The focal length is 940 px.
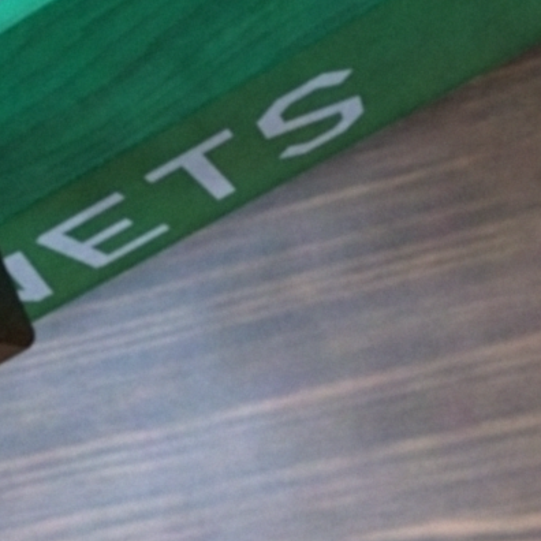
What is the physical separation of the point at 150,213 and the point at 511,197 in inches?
2.62

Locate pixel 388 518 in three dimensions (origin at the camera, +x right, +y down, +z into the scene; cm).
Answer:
(2.1, 4.5, 17.4)

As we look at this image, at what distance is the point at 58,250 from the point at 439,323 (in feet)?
0.233

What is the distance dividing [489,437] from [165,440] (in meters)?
0.060

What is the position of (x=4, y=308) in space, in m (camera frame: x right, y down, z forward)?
(-0.031, 0.004, 0.109)

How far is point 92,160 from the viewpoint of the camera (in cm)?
13.3

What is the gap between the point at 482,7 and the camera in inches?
5.97

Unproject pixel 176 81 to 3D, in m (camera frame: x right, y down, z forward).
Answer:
(-0.012, -0.025, 0.123)

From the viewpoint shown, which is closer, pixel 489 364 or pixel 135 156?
pixel 135 156

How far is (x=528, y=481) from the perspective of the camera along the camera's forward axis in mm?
170

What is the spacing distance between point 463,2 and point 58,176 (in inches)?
2.61

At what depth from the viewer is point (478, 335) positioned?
176 mm

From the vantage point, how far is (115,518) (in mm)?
183

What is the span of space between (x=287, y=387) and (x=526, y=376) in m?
0.043

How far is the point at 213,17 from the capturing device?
0.113 meters

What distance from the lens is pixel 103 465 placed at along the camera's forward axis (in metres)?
0.185

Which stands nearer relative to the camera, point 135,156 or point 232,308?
point 135,156

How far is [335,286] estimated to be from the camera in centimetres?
18.2

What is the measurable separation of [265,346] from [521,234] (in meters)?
0.051

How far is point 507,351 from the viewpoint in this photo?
0.174 metres
